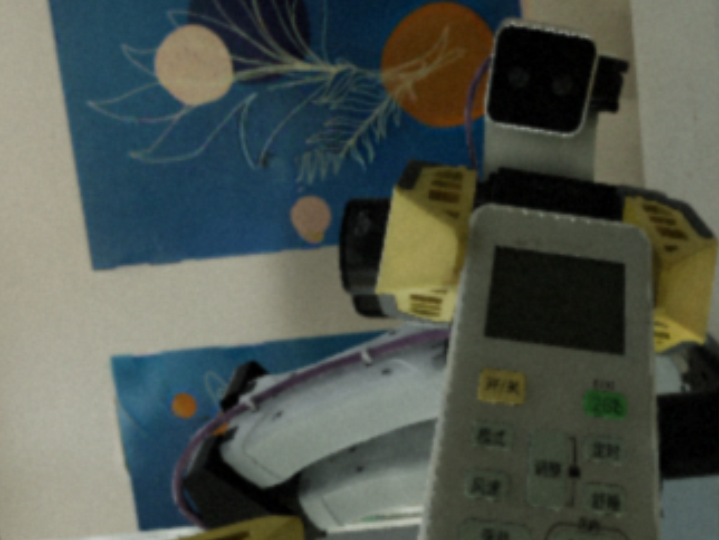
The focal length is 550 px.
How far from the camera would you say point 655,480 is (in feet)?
0.408

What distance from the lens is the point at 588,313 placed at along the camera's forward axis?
0.141 metres

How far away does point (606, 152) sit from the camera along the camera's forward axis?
2.151 feet

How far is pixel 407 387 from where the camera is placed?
0.375 meters

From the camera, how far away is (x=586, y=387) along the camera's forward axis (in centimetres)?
13.4

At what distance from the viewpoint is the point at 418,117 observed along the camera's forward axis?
28.09 inches

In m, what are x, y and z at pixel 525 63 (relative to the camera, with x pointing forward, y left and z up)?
(0.200, -0.067, 0.083)

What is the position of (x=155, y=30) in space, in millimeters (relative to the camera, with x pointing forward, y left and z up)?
(780, 247, 326)

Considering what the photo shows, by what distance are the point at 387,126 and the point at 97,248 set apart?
1.405ft

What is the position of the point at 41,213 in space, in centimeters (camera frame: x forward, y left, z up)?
(88.6, 39.4, 9.6)

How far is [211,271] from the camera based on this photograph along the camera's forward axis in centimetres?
84.4

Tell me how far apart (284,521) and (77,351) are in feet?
2.957

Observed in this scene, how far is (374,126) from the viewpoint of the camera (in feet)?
2.404

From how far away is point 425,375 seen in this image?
36.0 centimetres
